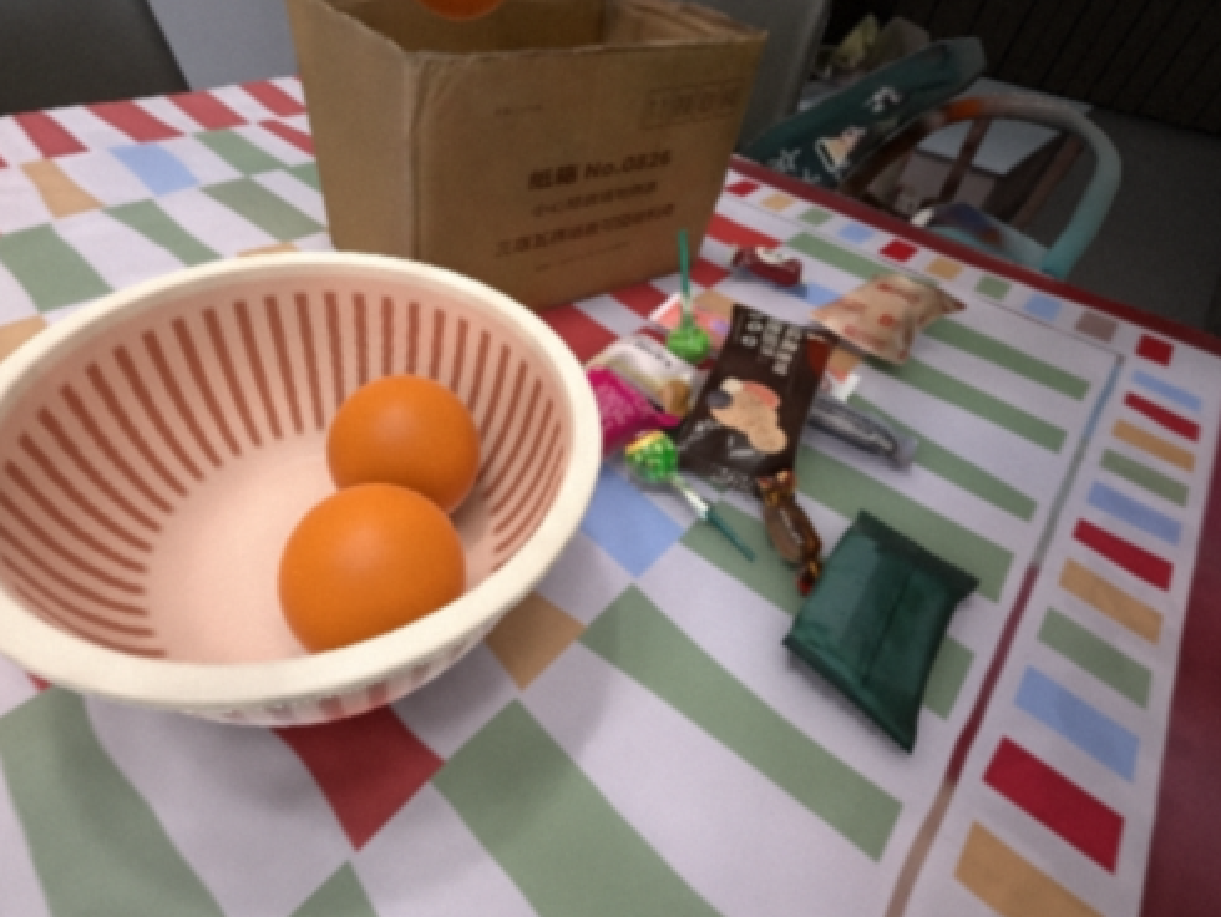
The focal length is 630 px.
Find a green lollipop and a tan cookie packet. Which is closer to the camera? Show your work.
Green lollipop: at (654, 447), depth ≈ 29.0 cm
Tan cookie packet: at (900, 315), depth ≈ 38.3 cm
Comparison: 29.0 < 38.3
Closer to the camera: green lollipop
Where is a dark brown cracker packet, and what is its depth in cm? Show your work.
Location: (746, 404)
Opposite edges: (705, 379), (806, 422)
Size in pixels = √((806 − 705)² + (422 − 379)²) = 110 px
Physical size ≈ 5.4 cm
Distance = focal length × physical size / size in pixels = 630 × 5.4 / 110 = 30.9 cm
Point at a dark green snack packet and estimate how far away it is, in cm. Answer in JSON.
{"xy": [878, 574], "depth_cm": 26.2}
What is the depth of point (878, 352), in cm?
38.8
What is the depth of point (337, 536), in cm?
18.7
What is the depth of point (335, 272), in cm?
26.5
